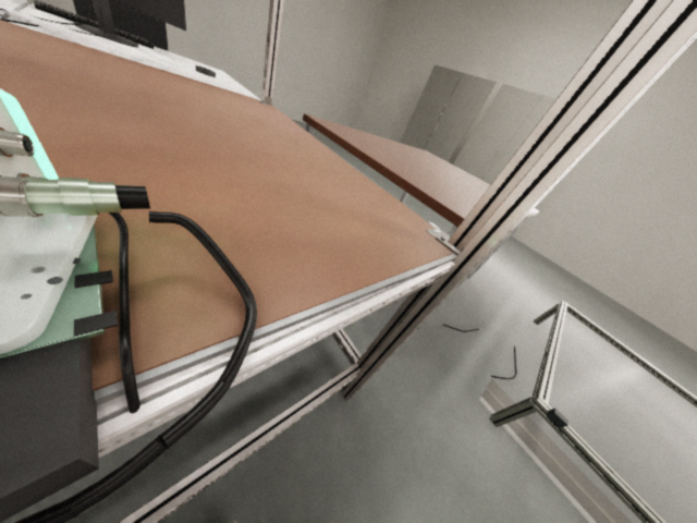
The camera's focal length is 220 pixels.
Say how much deeper pixel [308, 148] sits than pixel [347, 197]. Measure in centimetres. Answer in JSON. -> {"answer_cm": 20.1}
Compute the depth of pixel [122, 75] in camera coordinates. Measure in centimetres. Answer in JSON. -> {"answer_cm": 60.2}
Checking: how far is pixel [521, 165] from pixel [308, 148] in centimetres? Answer in JSON. -> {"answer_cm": 57.6}
Okay, pixel [76, 519] versus pixel [521, 165]: which one's closer to the camera? Answer in JSON. -> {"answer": "pixel [521, 165]"}
Give me the depth of pixel [306, 194]. Measure in centimetres. Answer in JSON. -> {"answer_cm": 43.8}
What's the depth to pixel [286, 281] in centimetres? Answer in JSON. -> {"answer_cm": 24.7}
how far pixel [347, 197] from pixel [122, 75]
Measure in centimetres. Answer in JSON. -> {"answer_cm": 73.6}
